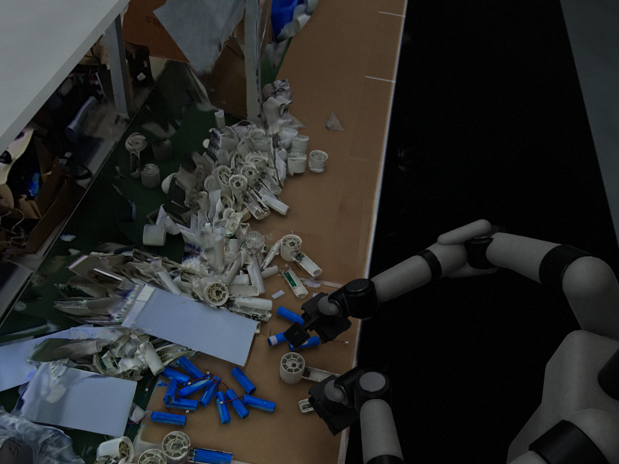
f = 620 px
<question>Range to pixel <80, 423>? Tell me briefly.</question>
<answer>It's 4.2ft away.</answer>
<question>how far away is pixel <156, 415> from the camera in this shot
Tell me briefly.</question>
<answer>Approximately 4.3ft.</answer>
<question>How far off is pixel <181, 129> from whoever took this picture? Tell me briefly.</question>
<answer>Approximately 6.8ft.</answer>
